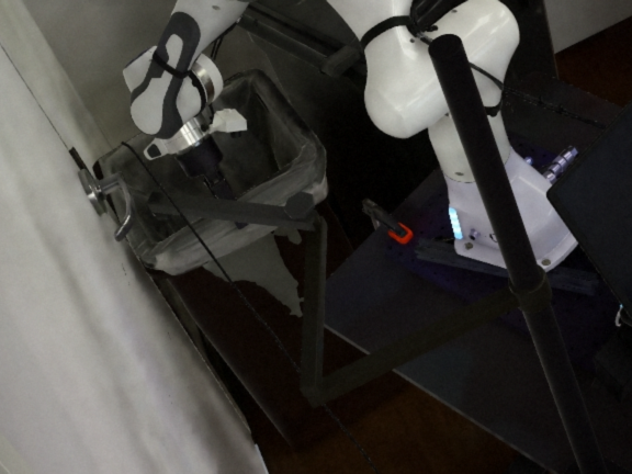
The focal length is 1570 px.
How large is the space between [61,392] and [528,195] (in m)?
0.92

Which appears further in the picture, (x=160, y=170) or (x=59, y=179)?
(x=160, y=170)

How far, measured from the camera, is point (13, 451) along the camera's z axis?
1375 millimetres

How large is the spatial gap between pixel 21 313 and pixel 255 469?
1.54 m

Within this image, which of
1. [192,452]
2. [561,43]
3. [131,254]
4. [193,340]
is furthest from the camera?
[561,43]

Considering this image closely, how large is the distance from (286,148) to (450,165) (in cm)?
64.8

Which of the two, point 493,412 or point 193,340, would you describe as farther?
point 193,340

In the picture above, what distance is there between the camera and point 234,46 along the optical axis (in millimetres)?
3535

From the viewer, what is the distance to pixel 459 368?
238.1 cm

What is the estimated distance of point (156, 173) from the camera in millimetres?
3075

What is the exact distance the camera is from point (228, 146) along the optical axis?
306.9cm

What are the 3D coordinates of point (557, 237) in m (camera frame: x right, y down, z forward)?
(0.368, 0.001, 2.382)

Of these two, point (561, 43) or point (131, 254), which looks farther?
point (561, 43)

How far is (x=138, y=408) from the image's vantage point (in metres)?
2.14

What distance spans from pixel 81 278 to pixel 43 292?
1.088 ft

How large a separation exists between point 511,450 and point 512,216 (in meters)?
1.53

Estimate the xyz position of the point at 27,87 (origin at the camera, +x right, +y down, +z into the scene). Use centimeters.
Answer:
(-48.3, -25.1, 263.0)

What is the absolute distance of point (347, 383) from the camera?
1.85m

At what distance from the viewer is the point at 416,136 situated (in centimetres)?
299.3

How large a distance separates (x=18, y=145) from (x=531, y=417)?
838mm

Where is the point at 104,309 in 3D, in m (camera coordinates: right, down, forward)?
(-0.306, 0.106, 2.273)

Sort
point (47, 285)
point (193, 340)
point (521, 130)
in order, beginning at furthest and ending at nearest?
point (193, 340) → point (521, 130) → point (47, 285)

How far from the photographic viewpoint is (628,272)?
2.11 meters
